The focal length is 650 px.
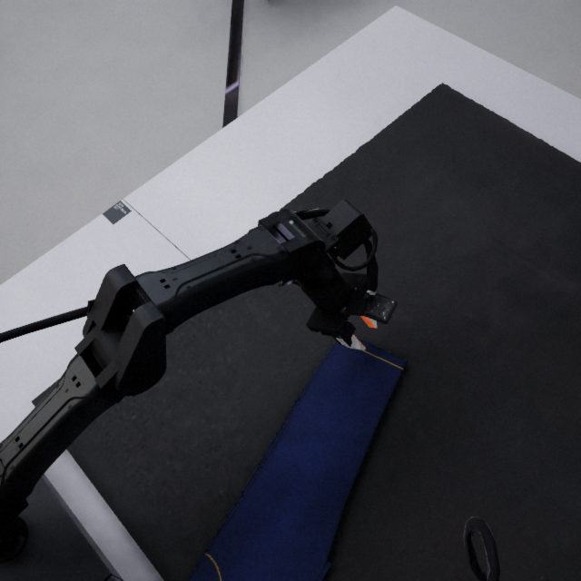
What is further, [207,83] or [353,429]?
[207,83]

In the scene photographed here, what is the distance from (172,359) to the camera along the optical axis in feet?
3.460

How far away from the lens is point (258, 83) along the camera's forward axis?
98.50 inches

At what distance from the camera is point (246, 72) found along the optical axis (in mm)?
2546

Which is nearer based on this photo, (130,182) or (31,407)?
(31,407)

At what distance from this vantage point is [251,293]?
3.639 feet

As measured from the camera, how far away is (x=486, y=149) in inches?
48.60

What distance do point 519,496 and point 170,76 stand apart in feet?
7.153

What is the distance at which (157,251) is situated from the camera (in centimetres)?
119.5

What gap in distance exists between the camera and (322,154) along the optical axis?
4.216 feet

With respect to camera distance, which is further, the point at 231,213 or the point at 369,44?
the point at 369,44

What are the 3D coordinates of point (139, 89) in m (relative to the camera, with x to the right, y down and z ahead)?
(-0.595, -0.791, 2.552)

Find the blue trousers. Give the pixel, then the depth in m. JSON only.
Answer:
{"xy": [296, 477], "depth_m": 0.922}

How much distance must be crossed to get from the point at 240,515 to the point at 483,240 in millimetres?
609

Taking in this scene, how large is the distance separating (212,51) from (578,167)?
6.018ft

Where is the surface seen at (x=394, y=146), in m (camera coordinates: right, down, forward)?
(0.202, -0.280, 1.261)

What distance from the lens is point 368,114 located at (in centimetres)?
133.3

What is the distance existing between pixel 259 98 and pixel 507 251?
158.1 centimetres
